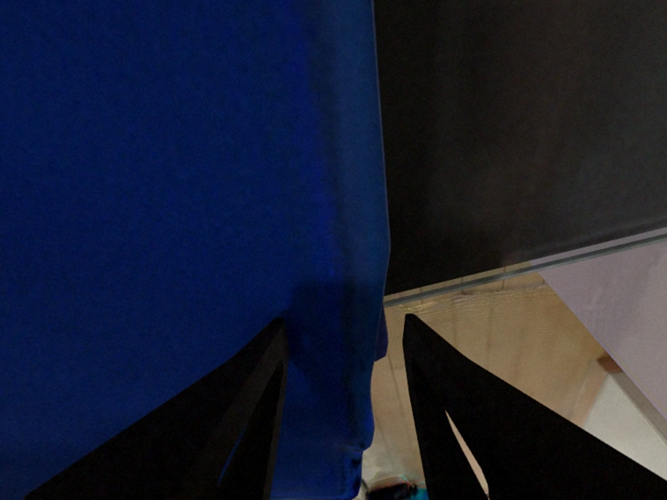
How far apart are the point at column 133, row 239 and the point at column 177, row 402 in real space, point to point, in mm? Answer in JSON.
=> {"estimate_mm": 48}
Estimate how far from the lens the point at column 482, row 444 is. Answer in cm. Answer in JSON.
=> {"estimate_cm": 5.5}
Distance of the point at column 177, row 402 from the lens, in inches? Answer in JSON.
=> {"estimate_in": 2.4}
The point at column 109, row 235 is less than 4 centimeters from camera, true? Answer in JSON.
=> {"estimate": false}
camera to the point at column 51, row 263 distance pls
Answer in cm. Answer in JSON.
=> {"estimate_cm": 9.3}
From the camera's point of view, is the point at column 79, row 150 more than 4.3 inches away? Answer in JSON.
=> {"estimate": false}
